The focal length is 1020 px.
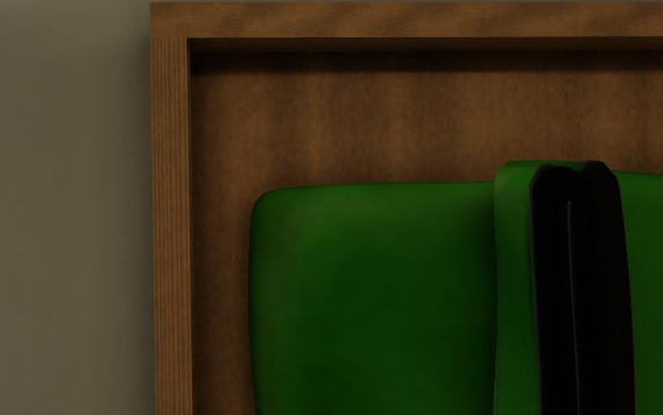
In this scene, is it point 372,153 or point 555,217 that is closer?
point 555,217

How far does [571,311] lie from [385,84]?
0.079 meters

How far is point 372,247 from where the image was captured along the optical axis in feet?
0.778

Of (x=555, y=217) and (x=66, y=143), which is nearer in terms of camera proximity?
(x=555, y=217)

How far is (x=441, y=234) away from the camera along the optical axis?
23.9 centimetres

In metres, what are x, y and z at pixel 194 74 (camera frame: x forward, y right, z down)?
(0.244, -0.033, -0.032)

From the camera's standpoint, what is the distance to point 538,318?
0.205 meters

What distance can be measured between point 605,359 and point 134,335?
11.6 cm

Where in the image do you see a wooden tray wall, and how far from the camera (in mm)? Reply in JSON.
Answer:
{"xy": [205, 18], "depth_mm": 228}

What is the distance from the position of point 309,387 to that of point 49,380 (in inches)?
2.51

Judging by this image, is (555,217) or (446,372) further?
(446,372)

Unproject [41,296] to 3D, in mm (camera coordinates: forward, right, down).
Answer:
(247, -70, 22)

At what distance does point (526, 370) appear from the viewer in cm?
21.1

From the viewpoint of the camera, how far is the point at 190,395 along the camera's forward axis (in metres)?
0.225

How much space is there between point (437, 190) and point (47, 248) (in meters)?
0.095

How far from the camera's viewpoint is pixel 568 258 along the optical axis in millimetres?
197

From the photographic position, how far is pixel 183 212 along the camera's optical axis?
0.741 ft

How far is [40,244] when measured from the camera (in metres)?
0.247
